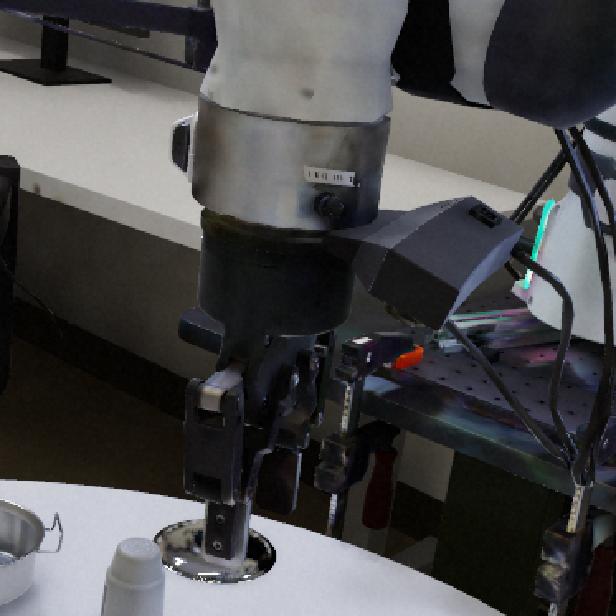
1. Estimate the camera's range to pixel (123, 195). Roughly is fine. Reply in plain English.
Around 1.85 m.
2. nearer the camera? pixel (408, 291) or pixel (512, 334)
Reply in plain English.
The closer one is pixel (408, 291).
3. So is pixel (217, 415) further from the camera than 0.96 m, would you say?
No.
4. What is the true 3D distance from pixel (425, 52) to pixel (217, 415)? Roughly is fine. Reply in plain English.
I get 0.19 m.
